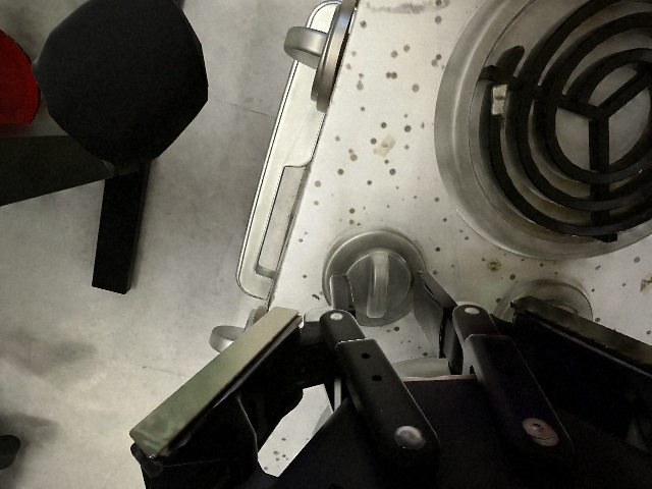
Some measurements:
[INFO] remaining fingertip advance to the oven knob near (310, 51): 5 cm
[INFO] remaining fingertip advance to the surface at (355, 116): 2 cm
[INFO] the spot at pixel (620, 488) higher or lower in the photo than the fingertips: lower
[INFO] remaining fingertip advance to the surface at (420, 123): 2 cm
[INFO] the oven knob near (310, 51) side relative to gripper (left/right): left
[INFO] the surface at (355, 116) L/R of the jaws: left
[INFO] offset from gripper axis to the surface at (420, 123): right: 2 cm, then up: 7 cm
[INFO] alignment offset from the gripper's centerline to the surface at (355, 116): left: 1 cm, then up: 8 cm
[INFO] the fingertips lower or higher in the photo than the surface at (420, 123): lower
